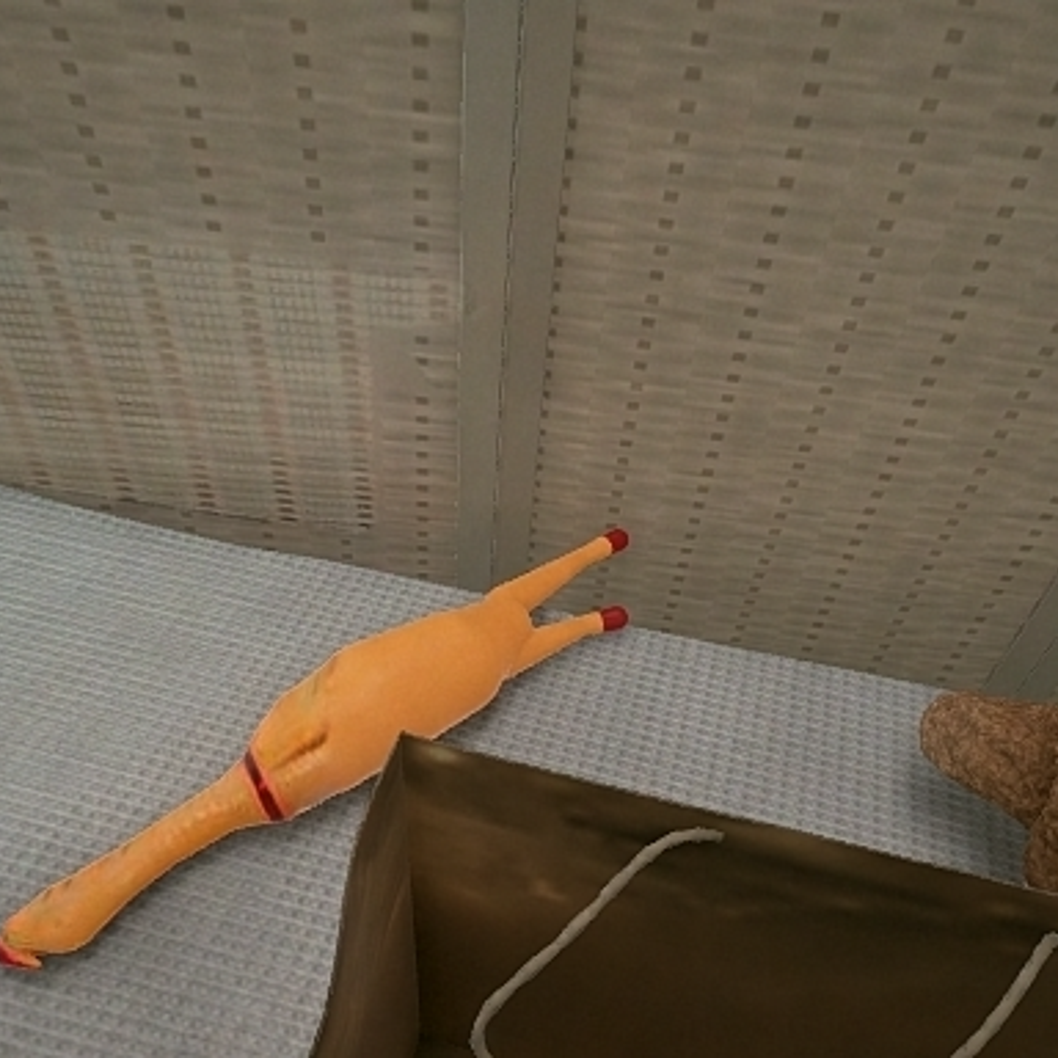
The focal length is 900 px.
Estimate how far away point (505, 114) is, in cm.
49.9
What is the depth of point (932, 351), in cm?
58.5
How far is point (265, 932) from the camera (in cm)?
48.3
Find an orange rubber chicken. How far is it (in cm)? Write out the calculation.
Location: (467, 670)
Endpoints: (280, 700), (336, 794)
Size in the image = sqrt((336 - 280)^2 + (794 - 700)^2) = 109 px
Physical size: about 6.3 cm
Distance from the camera = focal length * physical size / size in the image = 900 * 6.3 / 109 = 52.0 cm
